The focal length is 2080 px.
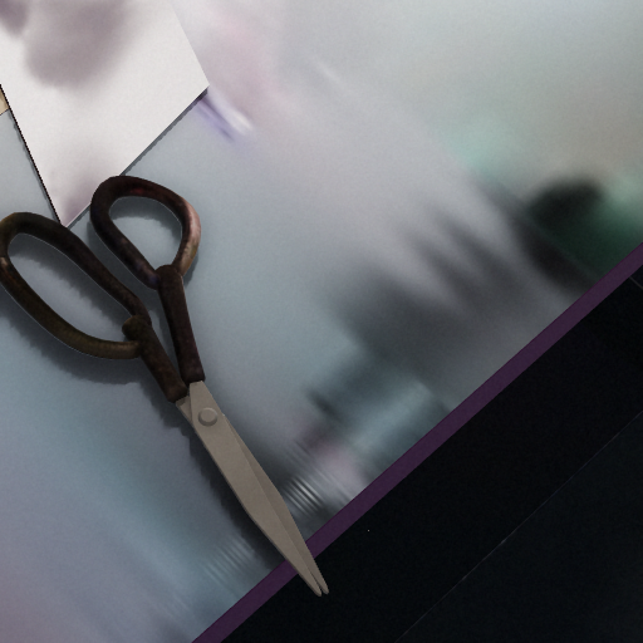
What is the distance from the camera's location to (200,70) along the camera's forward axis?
3.380 ft

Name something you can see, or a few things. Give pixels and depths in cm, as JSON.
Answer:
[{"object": "black handled scissors", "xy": [141, 338], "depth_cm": 94.9}]

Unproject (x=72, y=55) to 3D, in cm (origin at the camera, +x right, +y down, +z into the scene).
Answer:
(-12.3, -13.1, 102.8)

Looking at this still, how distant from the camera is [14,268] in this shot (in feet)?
3.154

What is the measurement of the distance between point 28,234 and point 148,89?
0.101m

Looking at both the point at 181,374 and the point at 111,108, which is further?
the point at 111,108

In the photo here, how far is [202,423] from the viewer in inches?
36.80

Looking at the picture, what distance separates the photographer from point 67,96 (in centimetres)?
101.7

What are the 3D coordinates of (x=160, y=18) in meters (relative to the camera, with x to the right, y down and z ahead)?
(-0.081, -0.152, 1.043)

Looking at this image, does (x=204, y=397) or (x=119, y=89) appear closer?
(x=204, y=397)

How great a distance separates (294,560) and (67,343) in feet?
0.480

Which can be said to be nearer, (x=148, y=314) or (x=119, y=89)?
(x=148, y=314)

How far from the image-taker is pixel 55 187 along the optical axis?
3.255 ft

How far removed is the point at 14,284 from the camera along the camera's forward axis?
0.956 metres

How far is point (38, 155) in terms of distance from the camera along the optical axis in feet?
3.280

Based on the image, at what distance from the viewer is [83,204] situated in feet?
3.246

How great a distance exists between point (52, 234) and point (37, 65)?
0.101m

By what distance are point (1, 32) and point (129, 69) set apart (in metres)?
0.067
